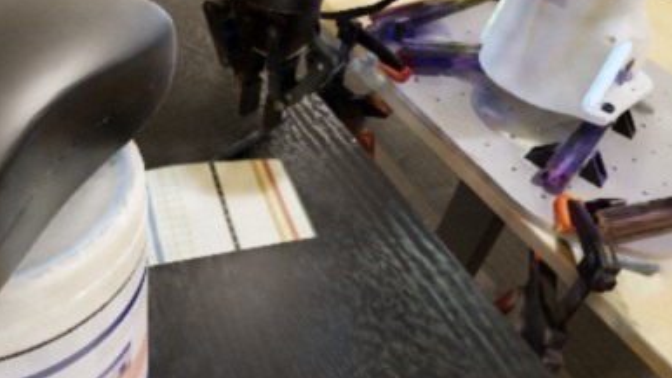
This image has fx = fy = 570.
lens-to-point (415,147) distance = 1.85 m
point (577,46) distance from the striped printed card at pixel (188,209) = 0.39 m
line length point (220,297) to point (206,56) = 0.33 m
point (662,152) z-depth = 0.64 m
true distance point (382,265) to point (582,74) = 0.28 m
